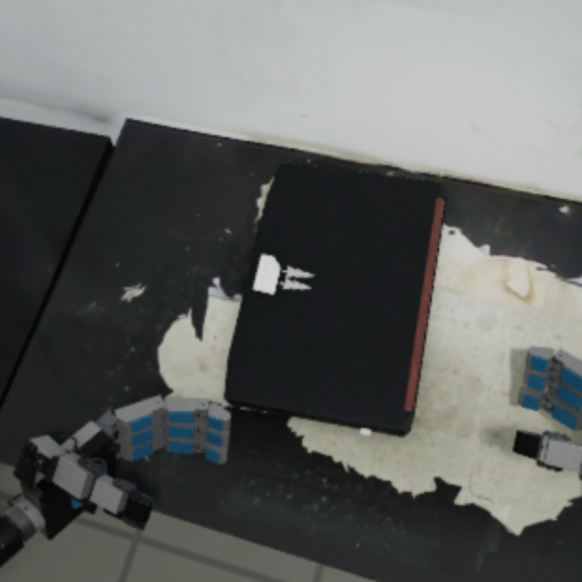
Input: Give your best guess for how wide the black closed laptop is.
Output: about 0.27 metres
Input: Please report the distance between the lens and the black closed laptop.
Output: about 1.31 metres
